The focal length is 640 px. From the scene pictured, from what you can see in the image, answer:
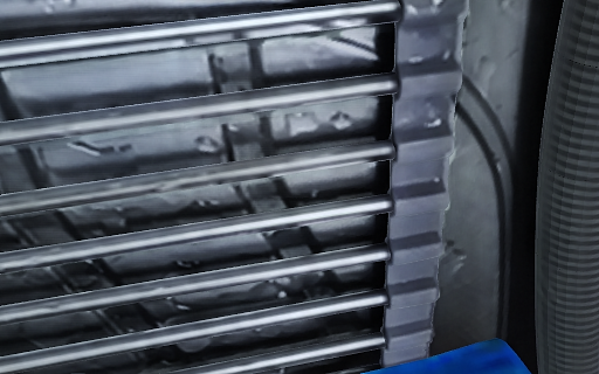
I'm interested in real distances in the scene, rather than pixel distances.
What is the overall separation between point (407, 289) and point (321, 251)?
0.032 meters

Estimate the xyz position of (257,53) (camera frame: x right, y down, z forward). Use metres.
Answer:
(-0.011, -0.034, 0.164)

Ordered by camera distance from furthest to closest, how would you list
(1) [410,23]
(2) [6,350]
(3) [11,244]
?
1. (2) [6,350]
2. (3) [11,244]
3. (1) [410,23]

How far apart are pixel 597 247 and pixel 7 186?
0.172 meters

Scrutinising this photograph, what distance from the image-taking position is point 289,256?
209 millimetres

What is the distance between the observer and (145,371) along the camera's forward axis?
0.724 ft

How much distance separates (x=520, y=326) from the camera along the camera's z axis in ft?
0.836

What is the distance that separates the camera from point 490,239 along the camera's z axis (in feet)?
0.733

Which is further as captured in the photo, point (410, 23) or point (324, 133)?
point (324, 133)

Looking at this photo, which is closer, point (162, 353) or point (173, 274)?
point (173, 274)

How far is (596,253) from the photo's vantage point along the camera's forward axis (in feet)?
0.646

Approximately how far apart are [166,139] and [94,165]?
0.021 m

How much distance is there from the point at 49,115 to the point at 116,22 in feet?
0.098

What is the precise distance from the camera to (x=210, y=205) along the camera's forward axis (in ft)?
0.615

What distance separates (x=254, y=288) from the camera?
21.0 cm

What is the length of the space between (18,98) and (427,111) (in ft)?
0.348

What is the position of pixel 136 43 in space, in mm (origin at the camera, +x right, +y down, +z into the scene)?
(-37, -33, 146)

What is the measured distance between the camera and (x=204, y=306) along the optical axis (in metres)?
0.210

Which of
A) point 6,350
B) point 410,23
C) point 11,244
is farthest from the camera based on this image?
point 6,350

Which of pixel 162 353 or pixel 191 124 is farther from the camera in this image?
pixel 162 353

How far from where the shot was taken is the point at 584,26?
158 millimetres

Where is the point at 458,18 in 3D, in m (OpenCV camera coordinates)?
(0.040, -0.043, 0.160)

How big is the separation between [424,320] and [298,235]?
58 millimetres
